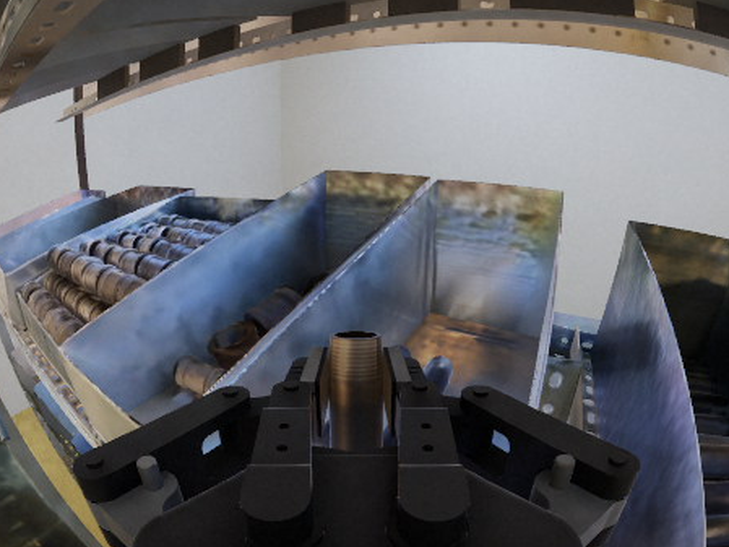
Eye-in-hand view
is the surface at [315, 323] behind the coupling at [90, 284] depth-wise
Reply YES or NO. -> NO
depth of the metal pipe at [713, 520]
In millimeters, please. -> 102 millimeters
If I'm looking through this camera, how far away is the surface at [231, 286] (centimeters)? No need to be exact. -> 32 centimeters
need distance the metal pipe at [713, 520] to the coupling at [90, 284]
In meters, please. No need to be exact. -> 0.49 meters
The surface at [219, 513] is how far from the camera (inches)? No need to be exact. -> 2 inches
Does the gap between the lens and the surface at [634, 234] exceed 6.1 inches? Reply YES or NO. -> YES
